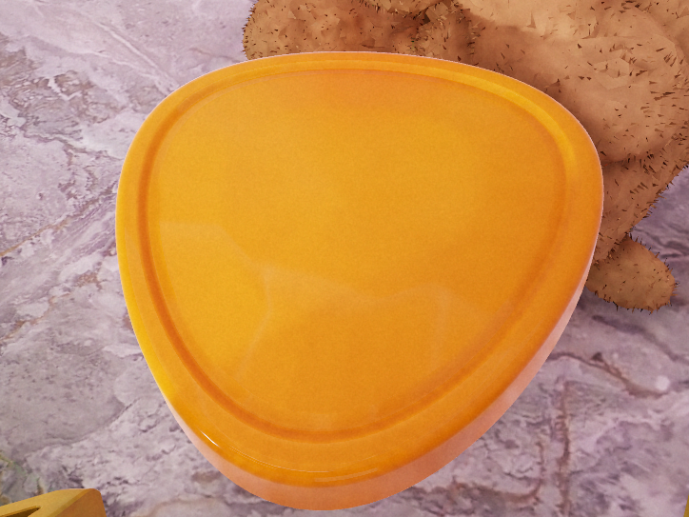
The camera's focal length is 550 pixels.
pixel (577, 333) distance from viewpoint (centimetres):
19.4
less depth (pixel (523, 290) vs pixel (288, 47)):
pixel (523, 290)
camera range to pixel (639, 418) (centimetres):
17.8
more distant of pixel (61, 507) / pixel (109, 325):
pixel (109, 325)
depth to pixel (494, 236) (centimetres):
9.6
